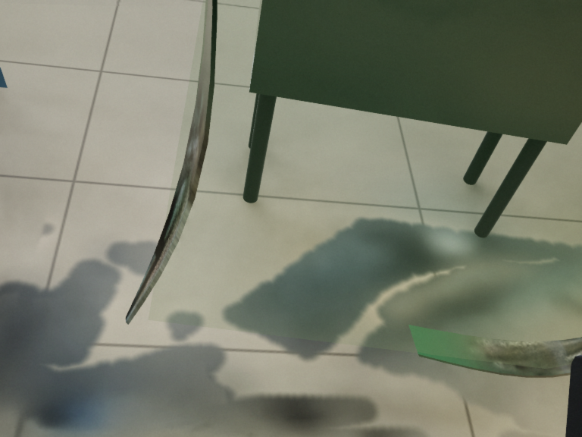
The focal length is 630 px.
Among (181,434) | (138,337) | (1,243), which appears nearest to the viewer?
(181,434)

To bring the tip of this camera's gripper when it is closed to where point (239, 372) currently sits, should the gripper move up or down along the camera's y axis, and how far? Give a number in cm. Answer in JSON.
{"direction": "down", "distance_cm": 20.2}

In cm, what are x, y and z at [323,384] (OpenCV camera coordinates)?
(4.8, 24.8, 94.6)

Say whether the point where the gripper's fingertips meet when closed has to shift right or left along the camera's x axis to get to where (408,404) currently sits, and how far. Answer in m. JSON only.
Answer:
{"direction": "right", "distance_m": 0.184}

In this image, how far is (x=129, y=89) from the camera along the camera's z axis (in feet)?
4.303

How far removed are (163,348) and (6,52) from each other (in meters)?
0.776

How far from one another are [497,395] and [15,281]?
767 millimetres

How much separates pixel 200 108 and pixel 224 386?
1.902ft

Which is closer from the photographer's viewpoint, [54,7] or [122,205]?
[122,205]

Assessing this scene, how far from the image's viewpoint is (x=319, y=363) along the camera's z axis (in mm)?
967

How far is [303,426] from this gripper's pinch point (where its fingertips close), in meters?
0.855

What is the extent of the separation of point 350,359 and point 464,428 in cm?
19.3

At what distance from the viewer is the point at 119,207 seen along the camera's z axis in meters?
1.102

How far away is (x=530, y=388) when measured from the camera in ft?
3.282

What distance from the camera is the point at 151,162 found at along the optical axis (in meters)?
1.185

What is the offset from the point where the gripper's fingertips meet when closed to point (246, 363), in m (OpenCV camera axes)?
(-0.060, 0.190, 0.861)

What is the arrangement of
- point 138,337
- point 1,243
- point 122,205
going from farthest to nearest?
point 122,205 > point 1,243 > point 138,337

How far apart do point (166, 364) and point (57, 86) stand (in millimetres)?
664

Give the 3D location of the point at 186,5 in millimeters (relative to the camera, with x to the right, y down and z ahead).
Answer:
(-256, -521, 1549)

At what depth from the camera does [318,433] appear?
895mm

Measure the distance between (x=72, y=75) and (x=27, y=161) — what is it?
0.853 ft

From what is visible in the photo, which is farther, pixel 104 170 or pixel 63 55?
pixel 63 55

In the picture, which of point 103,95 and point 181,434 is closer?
point 181,434

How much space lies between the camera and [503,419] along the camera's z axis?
0.956 m

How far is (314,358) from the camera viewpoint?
972 mm

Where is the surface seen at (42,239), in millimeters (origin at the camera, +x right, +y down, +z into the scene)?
(-406, 34, 1032)

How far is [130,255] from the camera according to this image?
104.0cm
